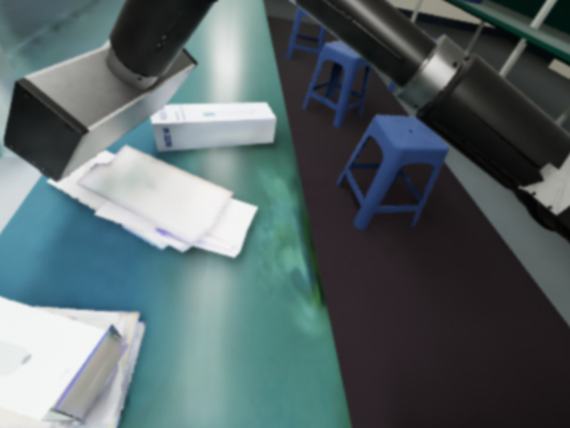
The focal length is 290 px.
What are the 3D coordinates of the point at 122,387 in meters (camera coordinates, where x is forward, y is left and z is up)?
(0.224, 0.121, -0.131)

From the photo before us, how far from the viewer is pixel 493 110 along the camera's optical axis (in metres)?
0.18

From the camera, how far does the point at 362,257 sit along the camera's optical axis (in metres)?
1.27

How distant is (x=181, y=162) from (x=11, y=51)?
1.486ft

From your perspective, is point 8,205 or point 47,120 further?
point 8,205

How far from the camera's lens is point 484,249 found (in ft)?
4.61

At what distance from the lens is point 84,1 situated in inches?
31.92

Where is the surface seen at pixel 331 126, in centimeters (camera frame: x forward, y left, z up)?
(202.5, -33.9, 62.4)

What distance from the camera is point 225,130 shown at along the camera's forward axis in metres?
0.43

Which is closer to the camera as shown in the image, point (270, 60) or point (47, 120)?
point (47, 120)

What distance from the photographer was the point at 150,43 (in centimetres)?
20.3

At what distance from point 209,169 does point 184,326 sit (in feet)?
0.73

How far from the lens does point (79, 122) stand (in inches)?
7.99

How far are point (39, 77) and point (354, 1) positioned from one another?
20.8 cm

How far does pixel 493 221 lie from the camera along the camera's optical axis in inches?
61.85

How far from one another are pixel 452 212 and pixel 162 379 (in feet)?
5.61
